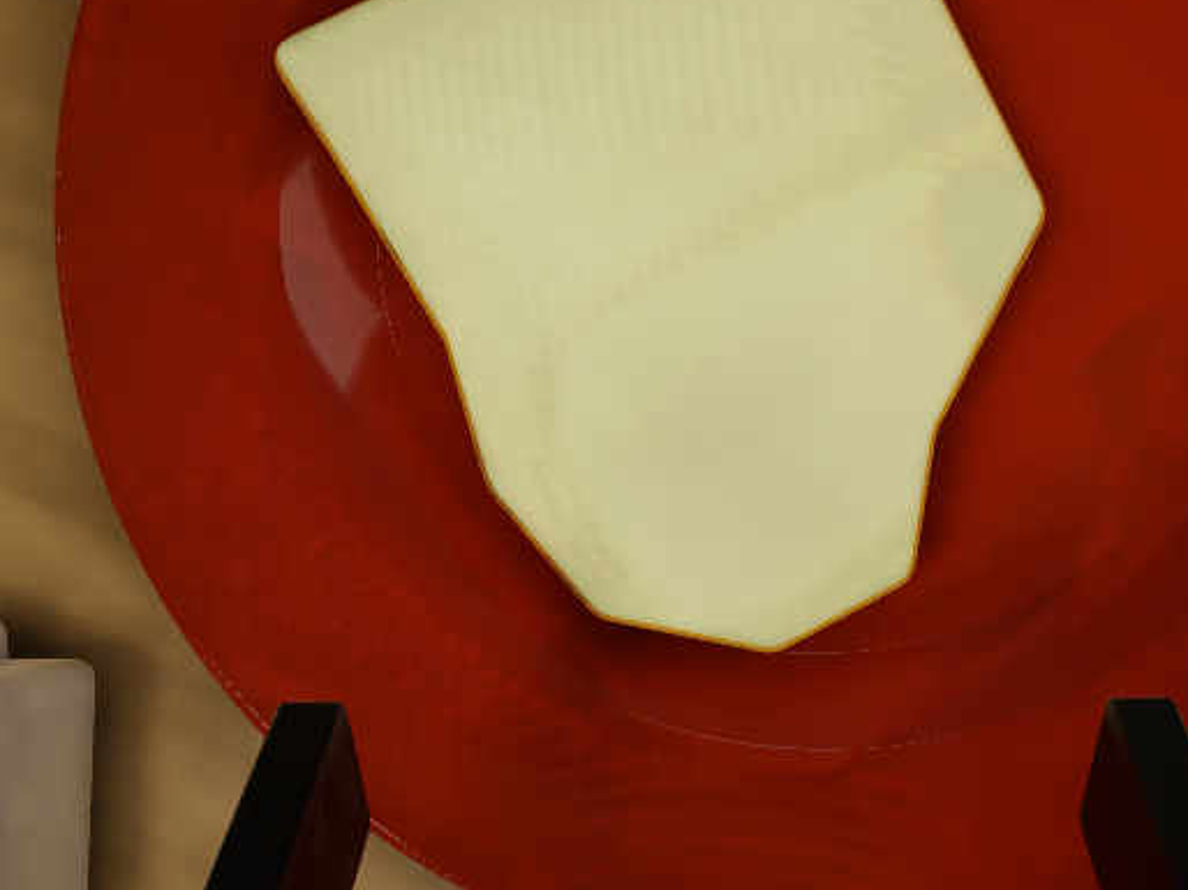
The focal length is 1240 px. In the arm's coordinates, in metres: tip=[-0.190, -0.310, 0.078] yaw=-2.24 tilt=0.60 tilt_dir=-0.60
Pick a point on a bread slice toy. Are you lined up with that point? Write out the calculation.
Bread slice toy: pixel (701, 153)
Where the gripper would land if it went straight down: (732, 640)
Error right in the picture ≈ -0.005 m
Error up in the picture ≈ 0.075 m
Picture right, in the arm's axes = (cos(yaw), sin(yaw)) = (cos(-2.24), sin(-2.24)) = (-0.620, -0.784)
Picture up, in the arm's axes = (-sin(yaw), cos(yaw)) = (0.784, -0.620)
Move = error right * picture right + error up * picture up = -0.005 * (-0.620, -0.784) + 0.075 * (0.784, -0.620) = (0.062, -0.043) m
Goal = tip + move = (-0.190, -0.310) + (0.062, -0.043) = (-0.128, -0.353) m
Distance to move = sqrt(0.062^2 + (-0.043)^2) = 0.075 m
Lined up (within 0.02 m)? 0.075 >= 0.02, so no
